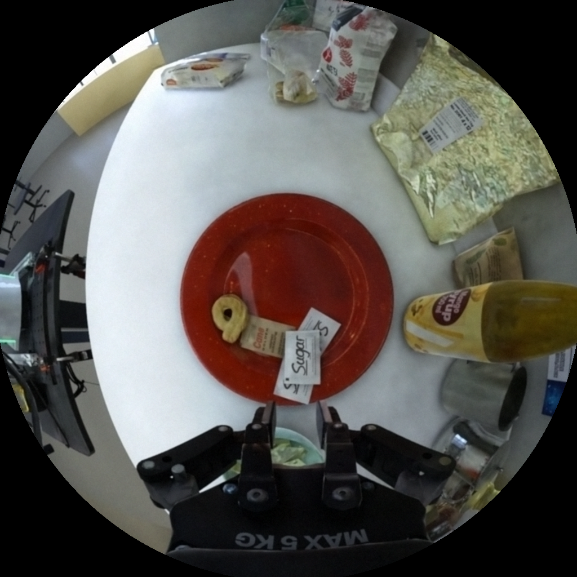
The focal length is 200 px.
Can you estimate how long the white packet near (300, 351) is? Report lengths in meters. About 0.062m
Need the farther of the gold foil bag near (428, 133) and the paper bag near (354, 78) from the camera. The paper bag
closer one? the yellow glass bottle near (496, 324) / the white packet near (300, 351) The yellow glass bottle
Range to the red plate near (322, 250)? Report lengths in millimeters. About 252mm
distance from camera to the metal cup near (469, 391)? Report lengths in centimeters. About 17.3cm
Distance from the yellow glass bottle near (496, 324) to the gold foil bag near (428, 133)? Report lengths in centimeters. About 29.4cm
